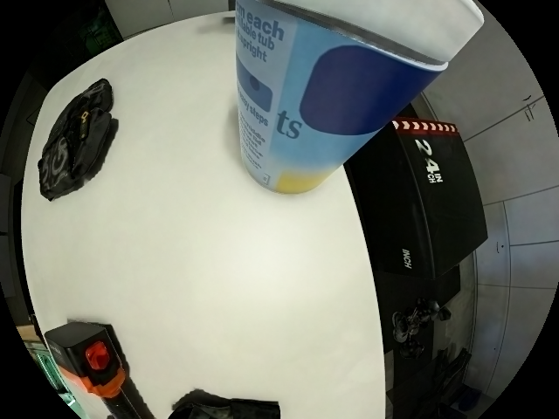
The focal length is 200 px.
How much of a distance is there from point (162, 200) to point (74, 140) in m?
0.18

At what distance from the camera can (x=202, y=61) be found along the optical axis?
0.23 m

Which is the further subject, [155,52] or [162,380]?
[155,52]

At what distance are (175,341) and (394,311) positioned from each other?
140.6 cm

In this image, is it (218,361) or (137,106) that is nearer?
(218,361)

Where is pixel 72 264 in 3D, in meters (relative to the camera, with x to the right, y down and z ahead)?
(-0.294, 0.079, 0.163)

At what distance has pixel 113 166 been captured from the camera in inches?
7.63

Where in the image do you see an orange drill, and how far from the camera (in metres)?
(96, 340), 0.121 metres

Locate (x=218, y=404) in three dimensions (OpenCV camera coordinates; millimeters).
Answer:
(-80, 259, 163)

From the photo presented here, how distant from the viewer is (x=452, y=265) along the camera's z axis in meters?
0.65

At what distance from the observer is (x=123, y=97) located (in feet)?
0.69

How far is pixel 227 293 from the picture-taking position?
0.19m

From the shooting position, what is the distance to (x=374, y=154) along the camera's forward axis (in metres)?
0.92

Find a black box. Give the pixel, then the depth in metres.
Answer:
(425,214), 0.667 metres

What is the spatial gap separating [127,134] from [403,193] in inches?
37.63

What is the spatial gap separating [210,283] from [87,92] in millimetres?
372

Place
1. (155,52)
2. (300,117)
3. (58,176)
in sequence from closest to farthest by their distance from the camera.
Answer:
(300,117)
(58,176)
(155,52)

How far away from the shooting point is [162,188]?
7.87 inches

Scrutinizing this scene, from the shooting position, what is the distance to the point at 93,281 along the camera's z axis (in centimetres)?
16.7
